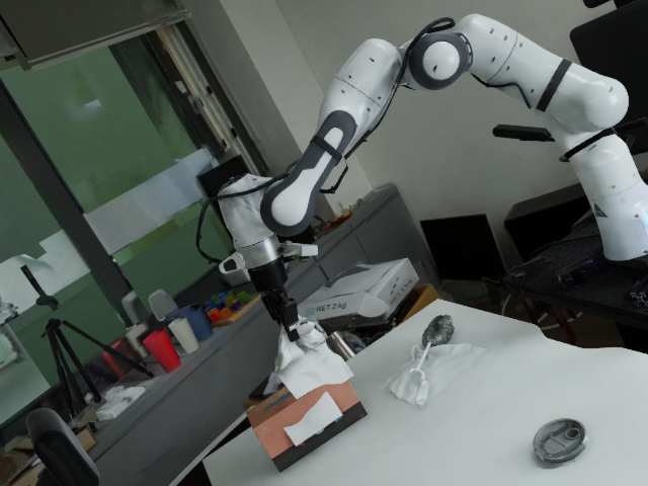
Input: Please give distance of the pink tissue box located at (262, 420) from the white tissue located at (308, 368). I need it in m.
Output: 0.18 metres.
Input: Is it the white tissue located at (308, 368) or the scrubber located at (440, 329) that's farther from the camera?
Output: The scrubber.
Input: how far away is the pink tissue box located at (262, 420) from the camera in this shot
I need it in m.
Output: 1.47 metres.
